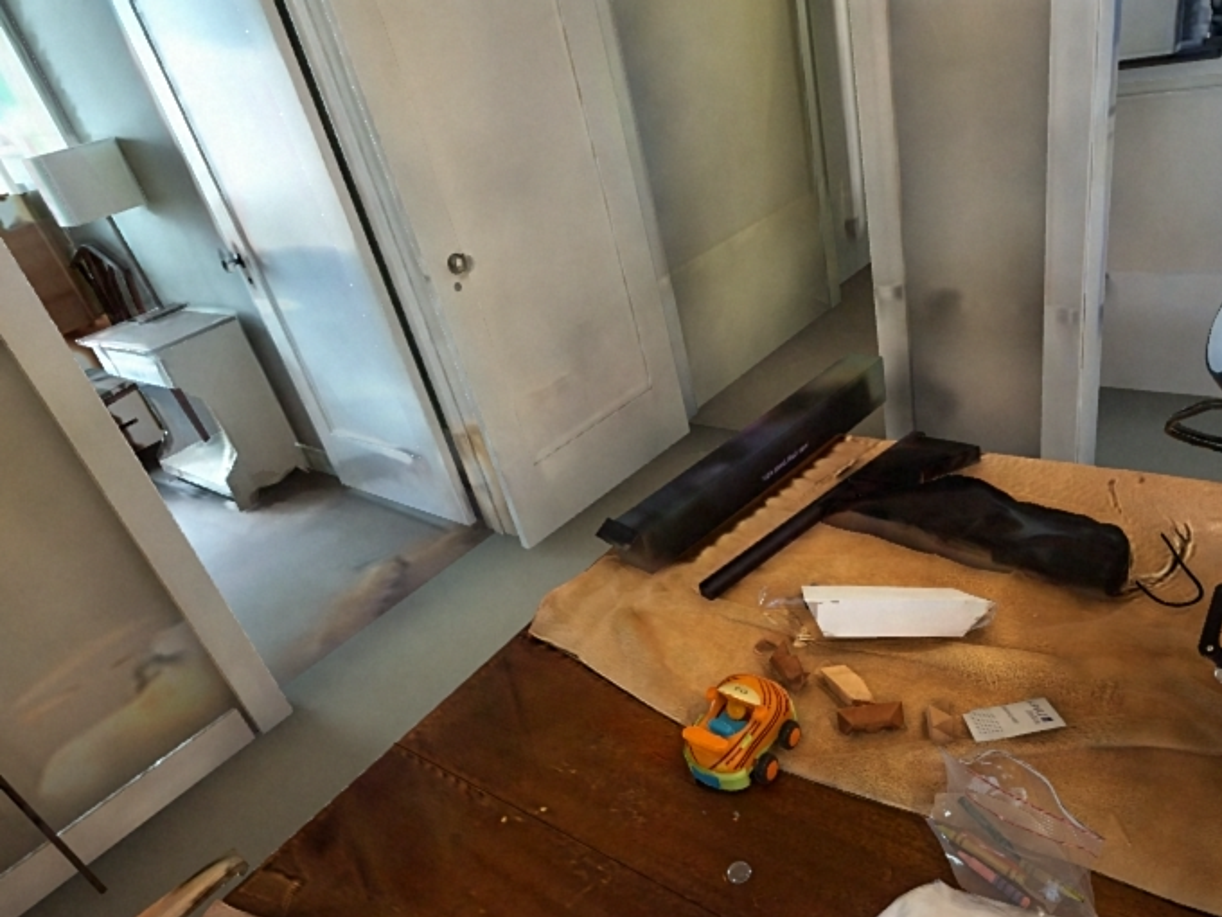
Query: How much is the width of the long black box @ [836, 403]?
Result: About 9.2 centimeters.
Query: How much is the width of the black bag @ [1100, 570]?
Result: About 10.4 centimeters.
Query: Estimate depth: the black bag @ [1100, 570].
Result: About 91.0 centimeters.
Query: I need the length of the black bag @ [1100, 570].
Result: About 30.6 centimeters.
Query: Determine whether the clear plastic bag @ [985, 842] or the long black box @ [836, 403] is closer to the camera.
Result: The clear plastic bag.
